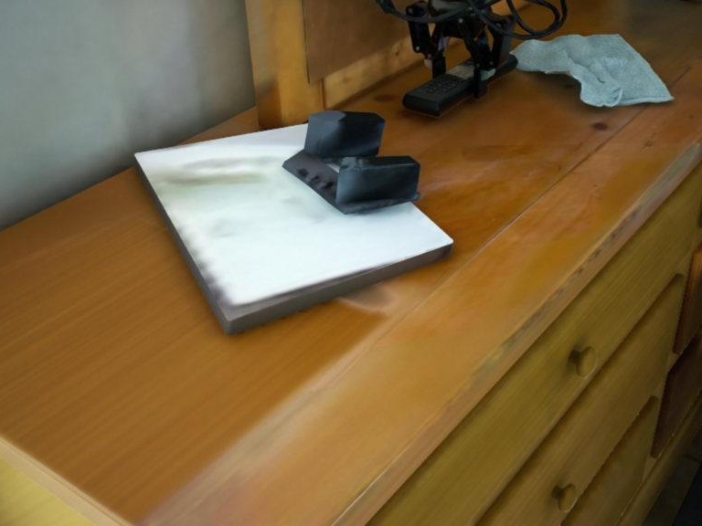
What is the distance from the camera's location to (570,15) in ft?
4.38

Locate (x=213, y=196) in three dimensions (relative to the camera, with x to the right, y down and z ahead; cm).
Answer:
(-13.6, -6.6, 86.7)

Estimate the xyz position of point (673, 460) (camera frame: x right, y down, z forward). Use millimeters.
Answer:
(602, 370, 1612)

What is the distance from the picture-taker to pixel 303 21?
3.219 ft

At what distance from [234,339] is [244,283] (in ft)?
0.19

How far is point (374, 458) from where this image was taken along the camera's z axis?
58.9 cm

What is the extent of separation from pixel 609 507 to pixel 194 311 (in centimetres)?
81.8

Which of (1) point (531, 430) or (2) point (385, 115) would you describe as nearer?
(1) point (531, 430)

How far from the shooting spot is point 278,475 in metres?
0.58

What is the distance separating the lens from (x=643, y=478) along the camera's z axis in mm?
1502

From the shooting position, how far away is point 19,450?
613mm

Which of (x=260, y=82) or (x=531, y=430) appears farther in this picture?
(x=260, y=82)

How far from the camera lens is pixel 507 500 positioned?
884 millimetres

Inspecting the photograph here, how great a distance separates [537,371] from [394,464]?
28.4 cm

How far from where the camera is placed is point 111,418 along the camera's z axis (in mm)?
634

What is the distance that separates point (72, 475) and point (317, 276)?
257 mm

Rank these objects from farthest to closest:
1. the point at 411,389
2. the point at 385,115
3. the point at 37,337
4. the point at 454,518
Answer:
the point at 385,115, the point at 454,518, the point at 37,337, the point at 411,389
